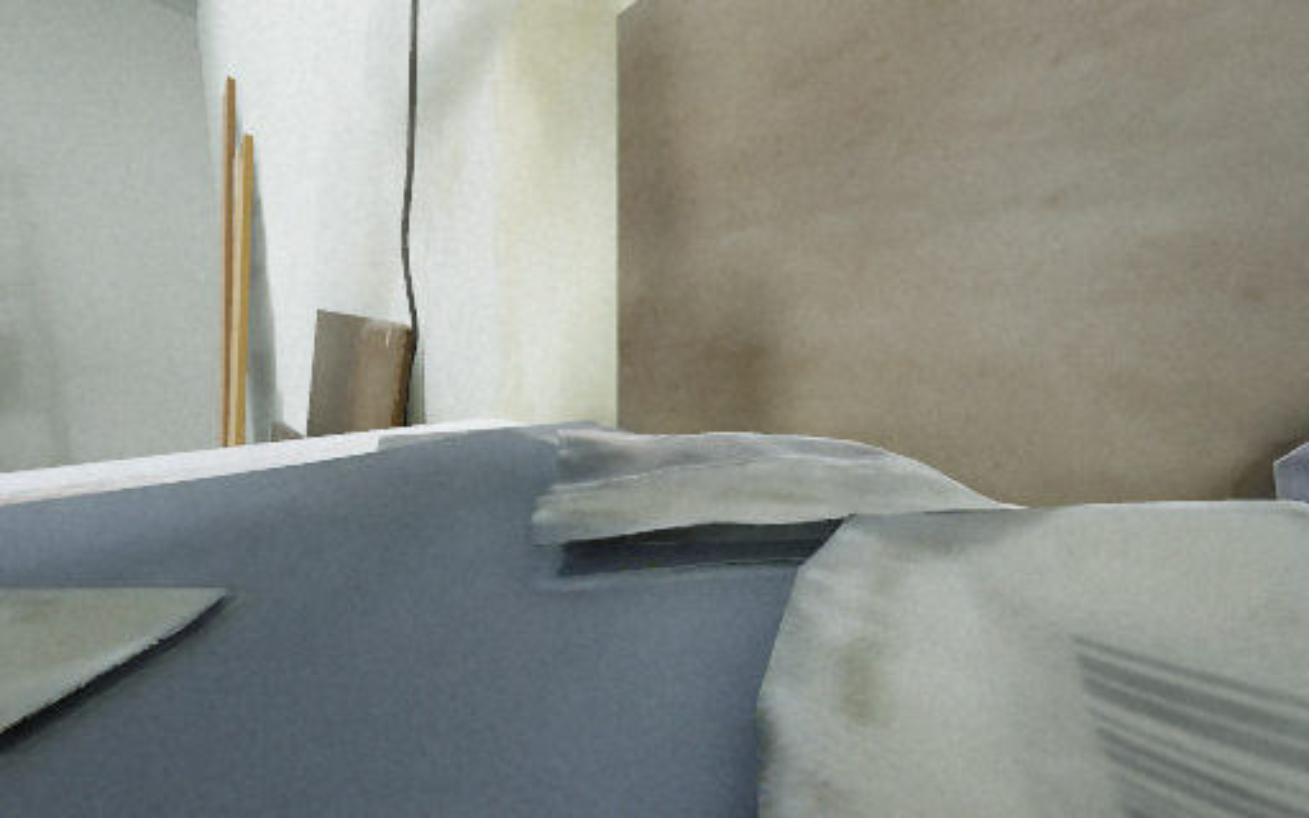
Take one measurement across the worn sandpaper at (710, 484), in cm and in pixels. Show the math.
True size ≈ 11.4 cm
Endpoints: (547, 488), (955, 480)
Apparent size = √((955 − 547)² + (488 − 480)²) = 408 px
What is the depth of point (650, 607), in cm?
7.5
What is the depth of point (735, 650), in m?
0.06
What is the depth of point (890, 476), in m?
0.12
